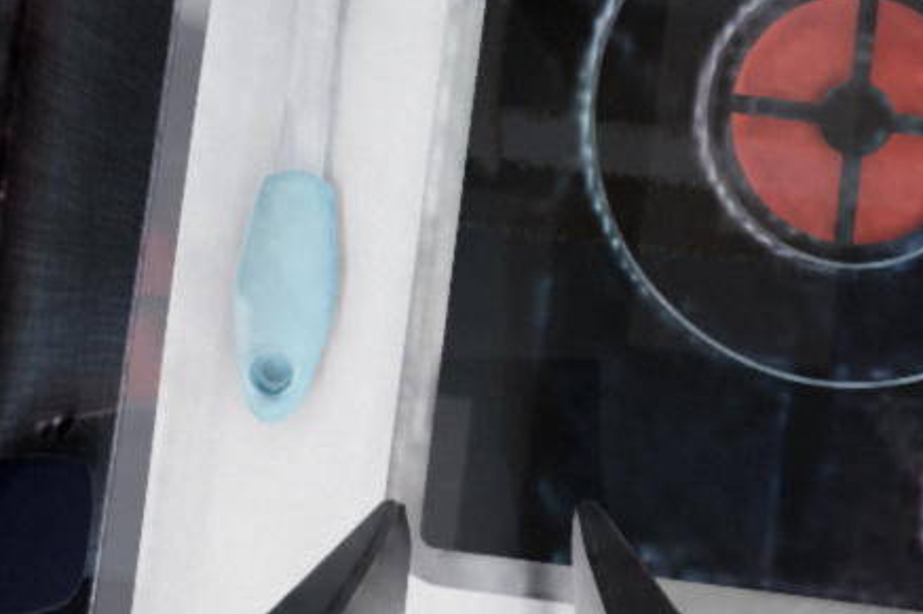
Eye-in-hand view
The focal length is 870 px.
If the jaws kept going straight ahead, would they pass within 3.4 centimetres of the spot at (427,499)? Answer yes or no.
No.

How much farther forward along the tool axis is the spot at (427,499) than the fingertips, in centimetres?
3.2

